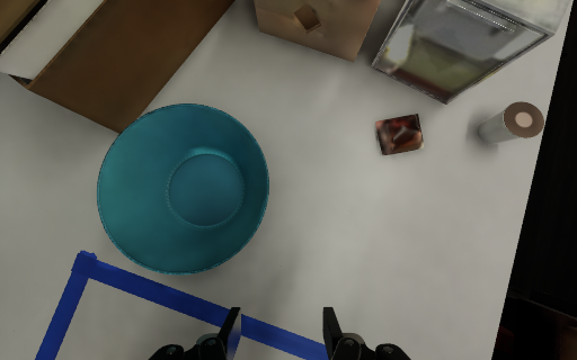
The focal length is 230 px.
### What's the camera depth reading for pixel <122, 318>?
approx. 290 mm

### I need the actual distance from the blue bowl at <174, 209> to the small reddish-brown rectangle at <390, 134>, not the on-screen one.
approx. 292 mm

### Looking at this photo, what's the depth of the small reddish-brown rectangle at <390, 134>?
approx. 296 mm

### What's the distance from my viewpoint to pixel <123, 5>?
approx. 220 mm

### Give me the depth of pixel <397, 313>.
approx. 287 mm

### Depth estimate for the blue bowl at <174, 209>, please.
approx. 302 mm

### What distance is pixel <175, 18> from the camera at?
approx. 273 mm

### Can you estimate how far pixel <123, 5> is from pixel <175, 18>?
approx. 63 mm

